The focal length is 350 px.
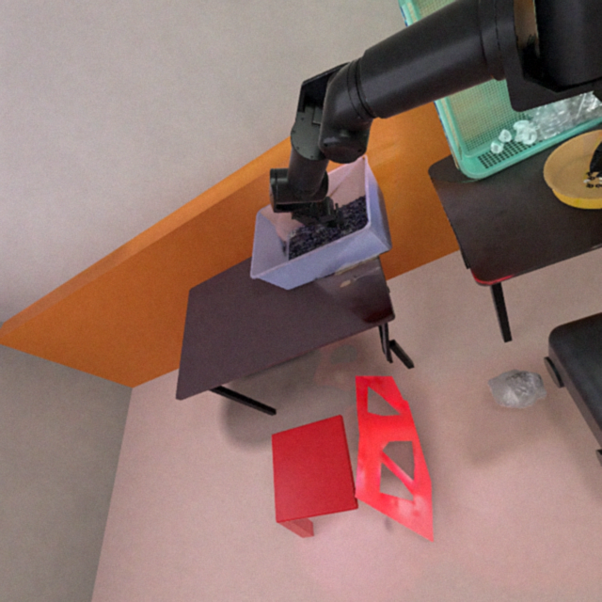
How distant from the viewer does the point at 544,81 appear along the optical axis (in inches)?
14.47

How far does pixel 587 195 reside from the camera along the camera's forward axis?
2.580 ft

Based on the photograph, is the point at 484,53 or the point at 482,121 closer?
the point at 484,53

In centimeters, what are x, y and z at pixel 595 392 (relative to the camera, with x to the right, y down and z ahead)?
(73.6, 22.9, 86.8)

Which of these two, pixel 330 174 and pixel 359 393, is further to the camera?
pixel 359 393

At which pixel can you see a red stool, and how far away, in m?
[316, 463], 1.099 m

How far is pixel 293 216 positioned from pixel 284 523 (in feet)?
3.092

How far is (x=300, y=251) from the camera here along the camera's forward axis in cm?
117.0

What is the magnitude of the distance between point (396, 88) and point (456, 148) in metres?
0.618

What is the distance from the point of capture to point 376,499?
3.343ft

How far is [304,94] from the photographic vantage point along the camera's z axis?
581 millimetres

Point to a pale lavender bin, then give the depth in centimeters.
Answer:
(354, 244), 97.7 centimeters

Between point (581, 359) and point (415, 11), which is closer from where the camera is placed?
point (415, 11)

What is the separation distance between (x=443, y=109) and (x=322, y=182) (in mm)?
407

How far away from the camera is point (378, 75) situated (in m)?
0.412

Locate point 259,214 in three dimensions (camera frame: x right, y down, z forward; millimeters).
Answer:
(-148, -304, 1227)

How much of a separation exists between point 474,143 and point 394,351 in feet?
2.295

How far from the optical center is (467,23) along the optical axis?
339 millimetres

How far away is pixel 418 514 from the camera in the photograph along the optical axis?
1.068 meters
